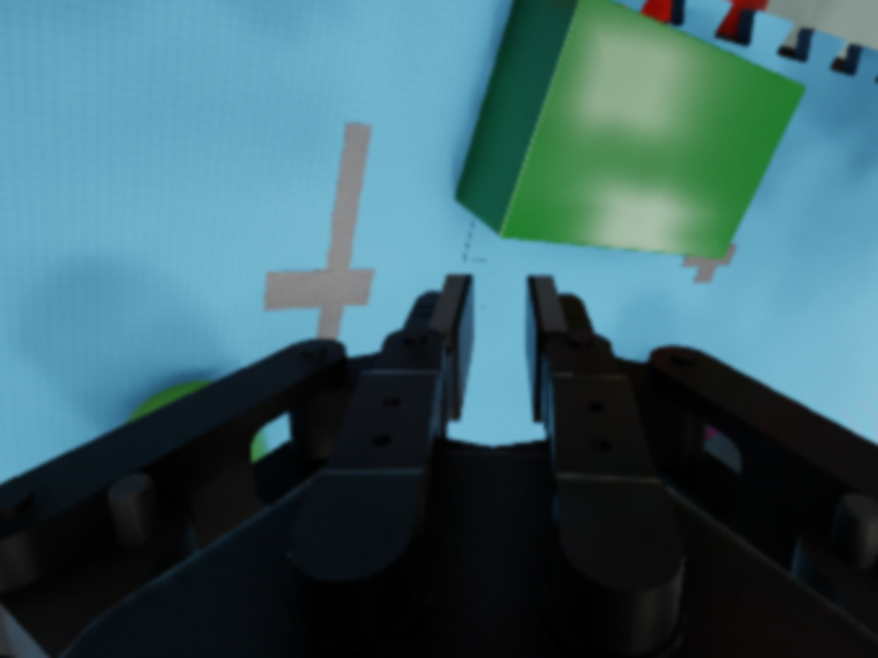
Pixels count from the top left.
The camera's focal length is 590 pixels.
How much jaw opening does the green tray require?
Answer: 10.3 centimeters
